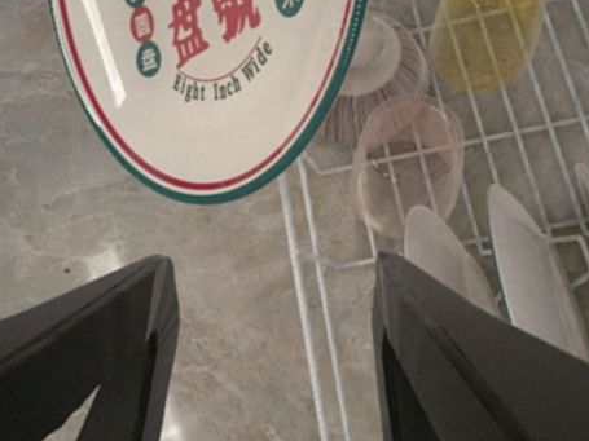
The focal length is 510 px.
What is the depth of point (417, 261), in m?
0.26
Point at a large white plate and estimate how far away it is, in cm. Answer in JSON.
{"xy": [179, 51], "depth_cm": 23.8}
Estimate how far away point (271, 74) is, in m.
0.20
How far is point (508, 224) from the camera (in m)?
0.27
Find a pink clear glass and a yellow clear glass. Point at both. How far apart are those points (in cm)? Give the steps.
Pink clear glass: at (407, 146), depth ≈ 31.6 cm
Yellow clear glass: at (506, 4), depth ≈ 32.8 cm
Gap across the image ≈ 11.5 cm
Depth gap = 32.8 - 31.6 = 1.2 cm
Total distance = √(gap across the image² + depth gap²) = √(11.5² + 1.2²) = 11.6 cm
